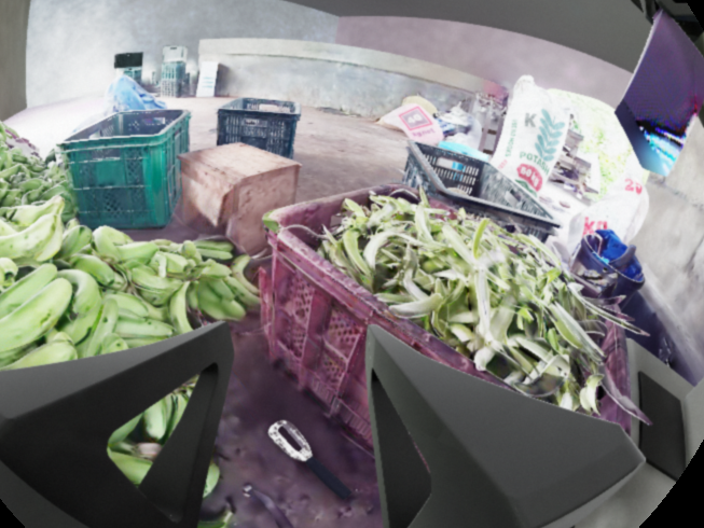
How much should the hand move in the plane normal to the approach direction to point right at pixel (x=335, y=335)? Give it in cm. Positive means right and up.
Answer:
1.6, -16.3
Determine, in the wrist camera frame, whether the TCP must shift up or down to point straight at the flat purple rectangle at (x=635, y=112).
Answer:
up
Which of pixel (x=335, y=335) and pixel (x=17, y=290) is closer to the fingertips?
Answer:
pixel (x=335, y=335)
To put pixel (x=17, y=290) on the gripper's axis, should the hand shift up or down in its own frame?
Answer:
down
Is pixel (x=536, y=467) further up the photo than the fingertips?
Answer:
no
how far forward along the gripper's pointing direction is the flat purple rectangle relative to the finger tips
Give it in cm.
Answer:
1.6
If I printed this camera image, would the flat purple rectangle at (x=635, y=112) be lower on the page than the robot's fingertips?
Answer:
no
